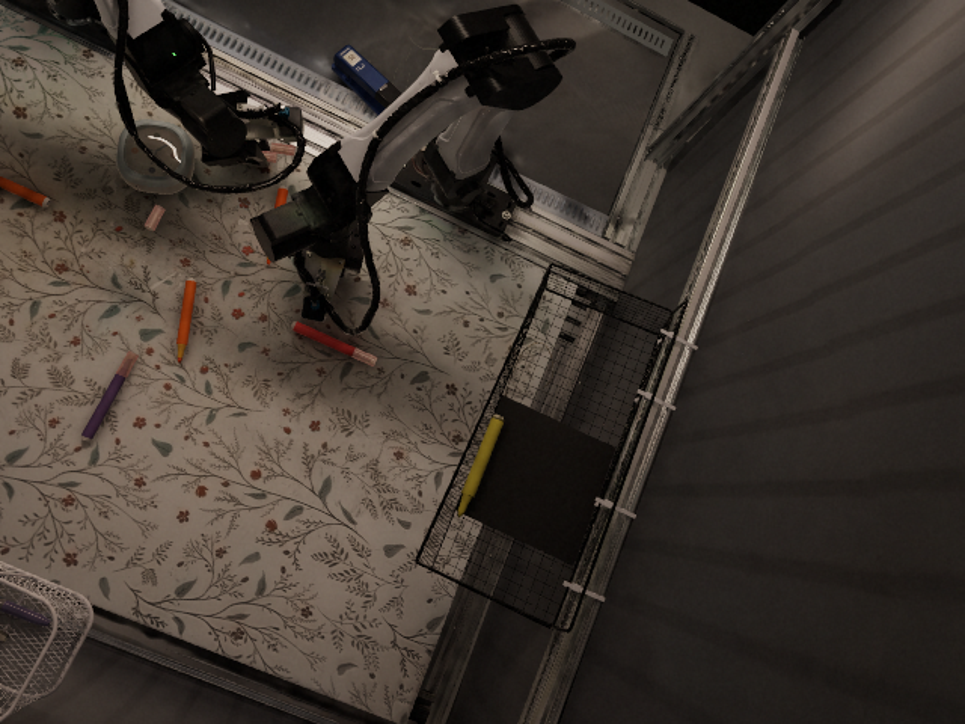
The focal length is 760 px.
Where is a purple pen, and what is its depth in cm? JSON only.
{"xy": [112, 388], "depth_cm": 103.4}
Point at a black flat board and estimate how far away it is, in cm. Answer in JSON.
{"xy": [554, 506], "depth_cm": 84.5}
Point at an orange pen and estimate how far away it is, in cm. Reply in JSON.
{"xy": [189, 297], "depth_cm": 107.6}
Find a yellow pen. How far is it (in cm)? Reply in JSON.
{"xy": [478, 469], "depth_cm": 83.9}
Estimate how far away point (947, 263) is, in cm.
47.7
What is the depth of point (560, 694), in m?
0.732
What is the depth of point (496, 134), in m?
0.973
